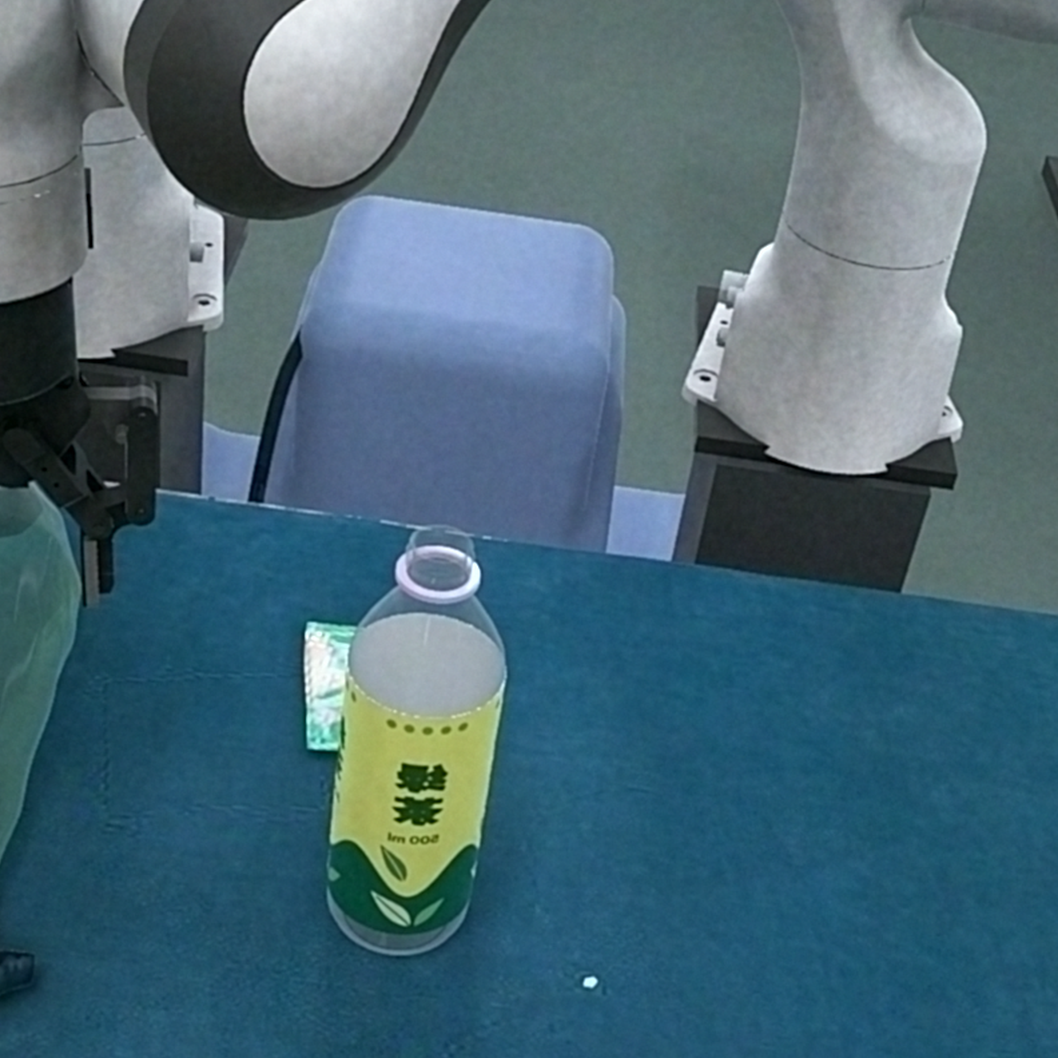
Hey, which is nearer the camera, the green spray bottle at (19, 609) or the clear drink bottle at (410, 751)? The clear drink bottle is nearer the lens.
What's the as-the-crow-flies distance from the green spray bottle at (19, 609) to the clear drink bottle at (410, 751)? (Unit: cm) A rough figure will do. ~24 centimetres
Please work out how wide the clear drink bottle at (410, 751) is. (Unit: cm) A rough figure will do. Maybe 7 centimetres.
